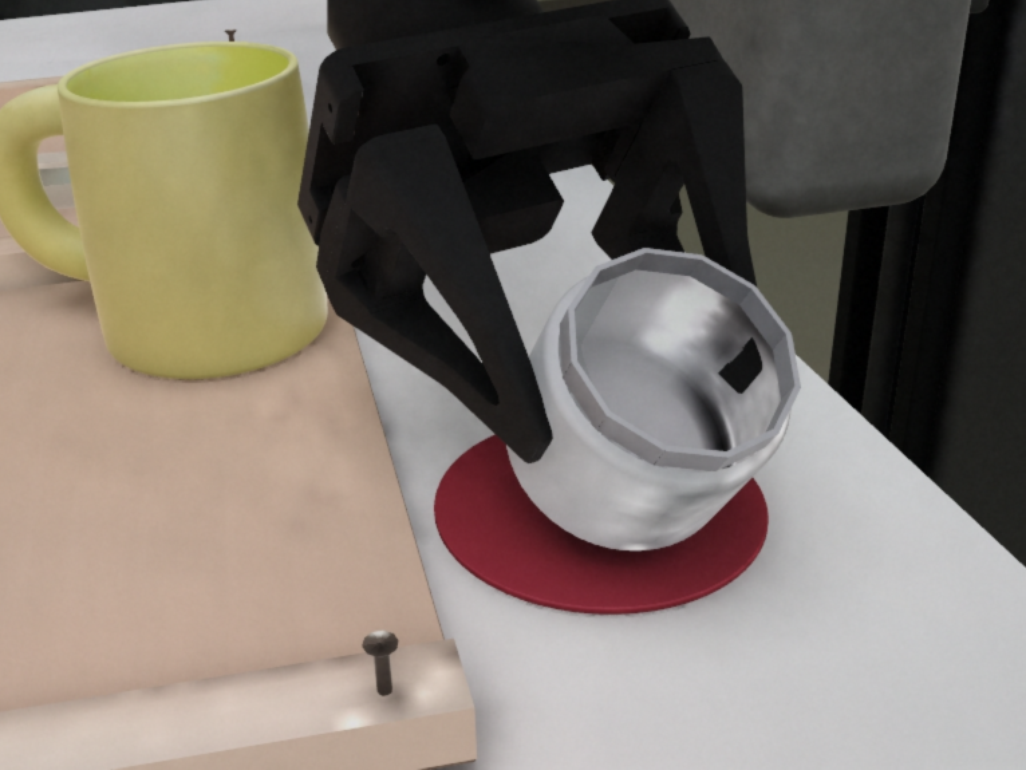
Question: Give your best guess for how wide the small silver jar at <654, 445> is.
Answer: Maybe 57 mm.

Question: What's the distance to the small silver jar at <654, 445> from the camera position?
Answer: 249 mm or so.

